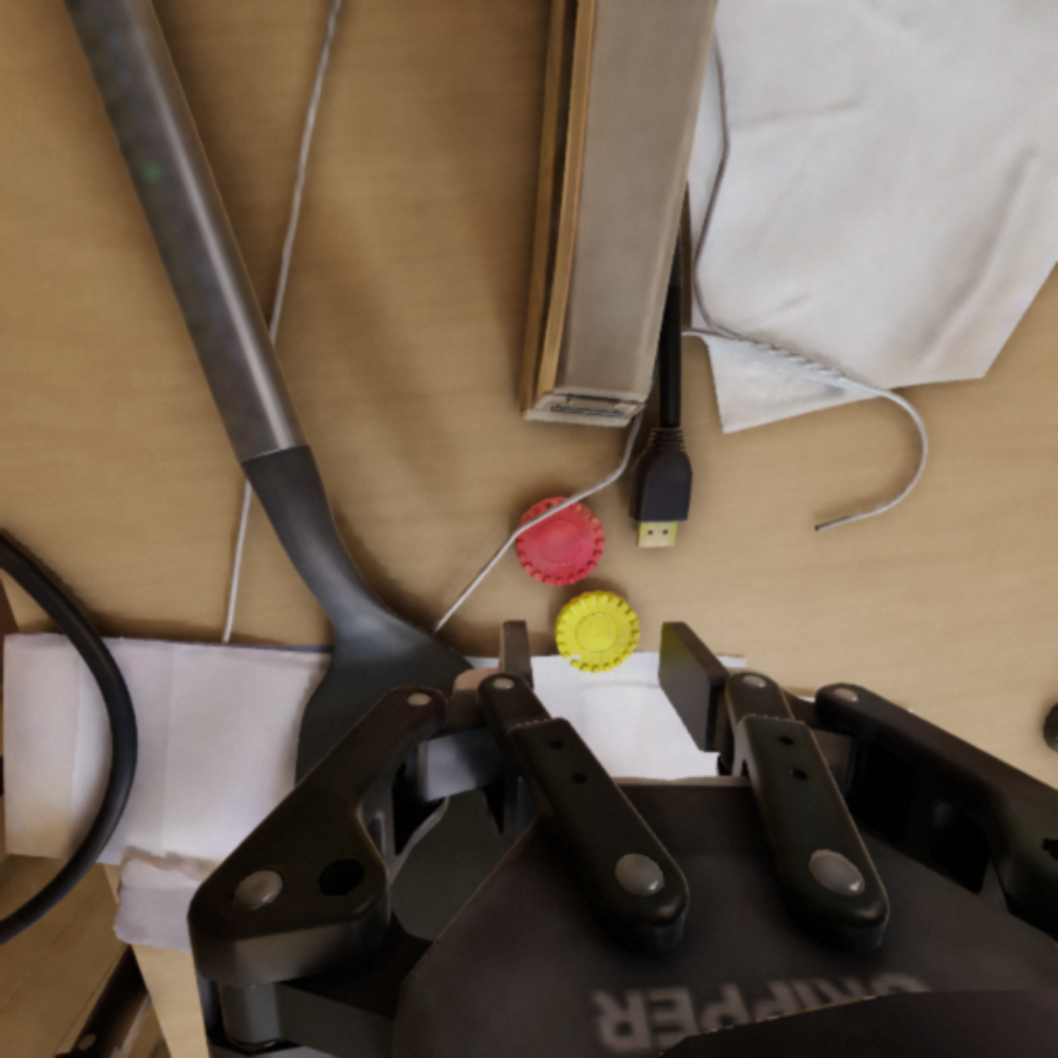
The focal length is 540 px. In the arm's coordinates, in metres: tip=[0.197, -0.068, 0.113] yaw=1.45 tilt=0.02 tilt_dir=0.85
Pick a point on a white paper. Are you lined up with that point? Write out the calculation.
White paper: at (245, 703)
Spot straight below the gripper: (576, 610)
Offset right in the picture: about -0.120 m
Offset up in the picture: about -0.034 m
Picture right, in the arm's axes = (cos(yaw), sin(yaw)) = (cos(1.45), sin(1.45)) = (0.121, 0.993)
Picture up, in the arm's axes = (-sin(yaw), cos(yaw)) = (-0.993, 0.121)
Move = offset right * picture right + offset up * picture up = -0.120 * (0.121, 0.993) + (-0.034) * (-0.993, 0.121) = (0.019, -0.123) m
New position = tip + move = (0.197, -0.068) + (0.019, -0.123) = (0.216, -0.191) m
Length of the move = sqrt(0.019^2 + (-0.123)^2) = 0.124 m
Lined up (within 0.02 m)? 0.124 >= 0.02, so no
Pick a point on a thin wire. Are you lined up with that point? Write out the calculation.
Thin wire: at (726, 124)
Spot straight below the gripper: (576, 610)
Offset right in the picture: about 0.038 m
Offset up in the picture: about 0.159 m
Picture right, in the arm's axes = (cos(yaw), sin(yaw)) = (cos(1.45), sin(1.45)) = (0.121, 0.993)
Picture up, in the arm's axes = (-sin(yaw), cos(yaw)) = (-0.993, 0.121)
Move = offset right * picture right + offset up * picture up = 0.038 * (0.121, 0.993) + 0.159 * (-0.993, 0.121) = (-0.153, 0.057) m
New position = tip + move = (0.197, -0.068) + (-0.153, 0.057) = (0.044, -0.011) m
Length of the move = sqrt((-0.153)^2 + 0.057^2) = 0.163 m
Lined up (within 0.02 m)? 0.163 >= 0.02, so no
